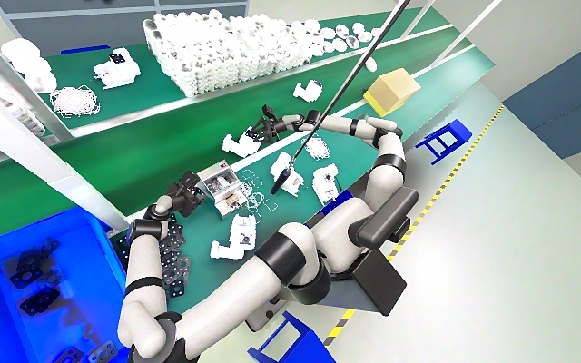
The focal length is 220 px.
At what distance from the camera does the spot at pixel x=300, y=117 appear in centimeters? Round it. Digits only.
85
Is the grey box @ x=228, y=205 nearer than 200 centimetres to the camera or not?
Yes
Which is nearer to the camera, would you say: the spot at pixel x=220, y=102 or the spot at pixel x=73, y=293?
spot at pixel x=73, y=293
What's farther from the viewpoint: the spot at pixel x=317, y=77 or the spot at pixel x=201, y=103?
spot at pixel x=317, y=77
From the camera, how far is the spot at pixel x=203, y=345 in centimeters? Round it. Digits only.
33
